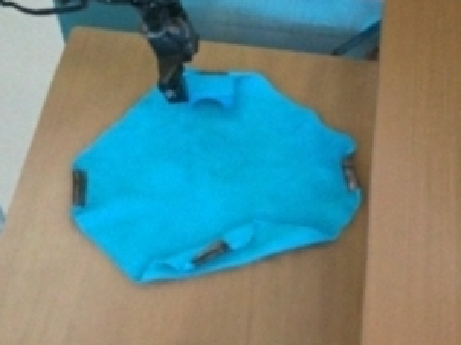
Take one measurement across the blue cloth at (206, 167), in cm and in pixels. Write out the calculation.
Real size ≈ 33.5 cm
Edge pixels: (73, 198), (346, 135)
Size in pixels = √((346 − 73)² + (198 − 135)²) = 280 px
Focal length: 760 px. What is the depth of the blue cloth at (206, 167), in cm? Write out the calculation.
Depth = focal length × real size / size in pixels = 760 × 33.5 / 280 = 90.9 cm
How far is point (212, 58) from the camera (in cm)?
99.8
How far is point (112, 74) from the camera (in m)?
0.987
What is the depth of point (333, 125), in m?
0.939
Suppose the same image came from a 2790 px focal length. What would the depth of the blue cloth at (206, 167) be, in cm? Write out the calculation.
Depth = focal length × real size / size in pixels = 2790 × 33.5 / 280 = 333.8 cm
